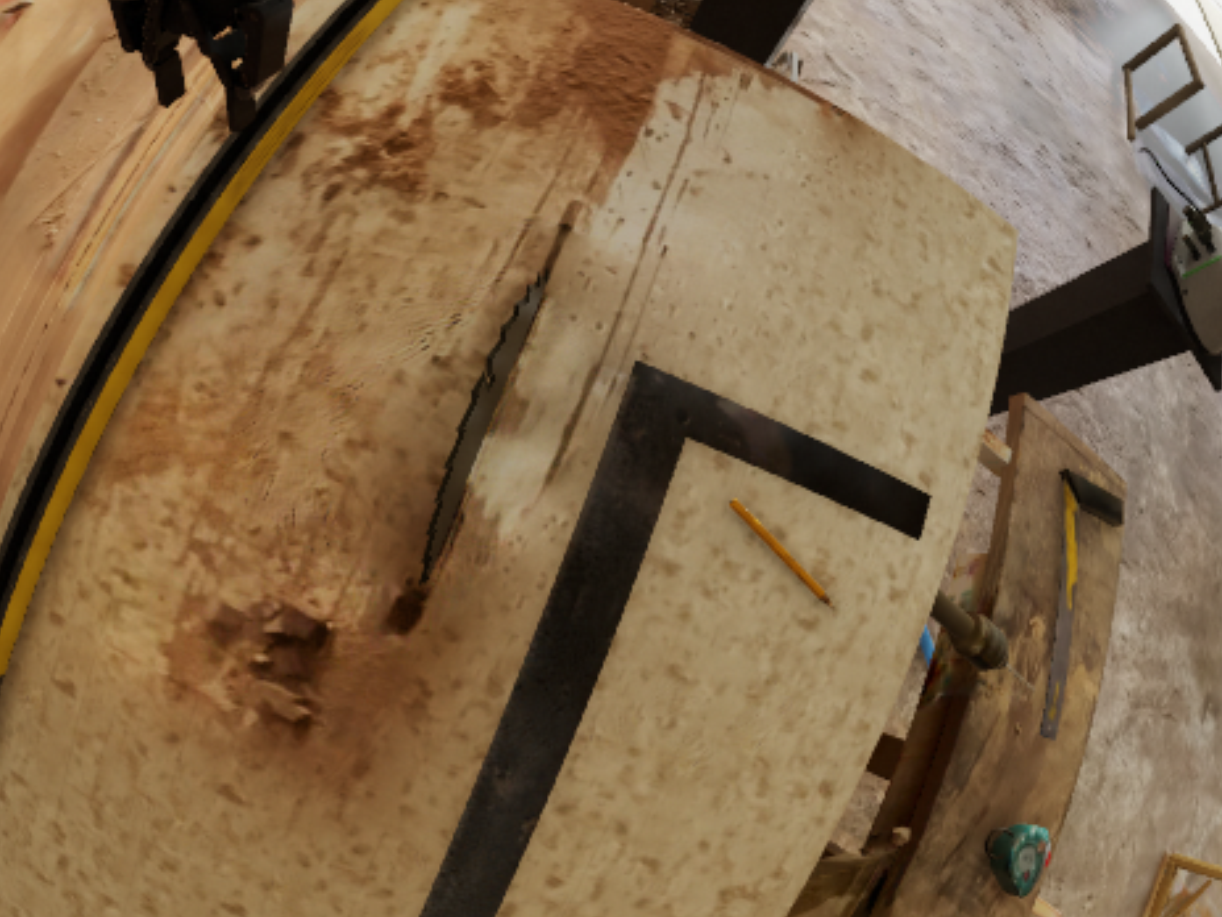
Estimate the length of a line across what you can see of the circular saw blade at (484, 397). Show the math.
Physical span: about 18.5 cm
Edge pixels: (424, 550), (530, 285)
Span in pixels = sqrt((530 - 424)^2 + (550 - 285)^2) = 285 px
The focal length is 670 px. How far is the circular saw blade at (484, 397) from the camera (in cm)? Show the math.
Distance from the camera = focal length * physical span / span in pixels = 670 * 18.5 / 285 = 43.5 cm
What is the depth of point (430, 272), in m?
0.459
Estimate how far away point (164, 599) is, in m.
0.429
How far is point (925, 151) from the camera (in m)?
1.362
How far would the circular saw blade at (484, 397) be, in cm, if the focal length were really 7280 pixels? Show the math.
Distance from the camera = focal length * physical span / span in pixels = 7280 * 18.5 / 285 = 472.6 cm
